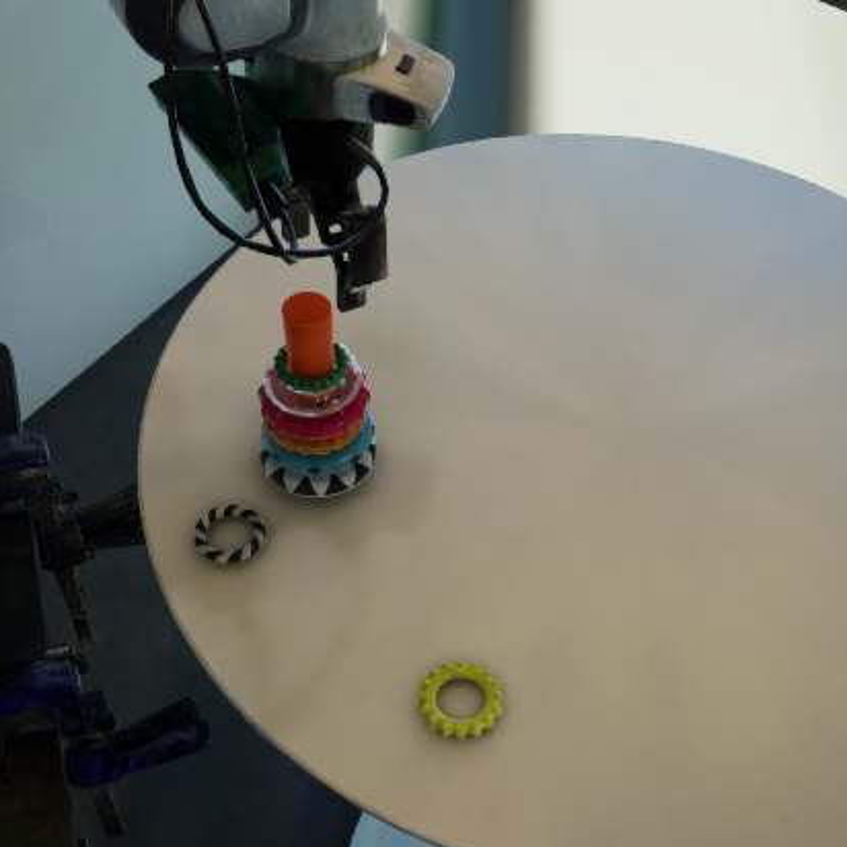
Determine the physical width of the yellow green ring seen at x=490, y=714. It's about 67 millimeters across.
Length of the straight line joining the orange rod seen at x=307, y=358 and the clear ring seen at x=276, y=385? ~41 millimeters
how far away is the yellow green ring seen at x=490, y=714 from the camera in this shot 1138 millimeters from the camera.
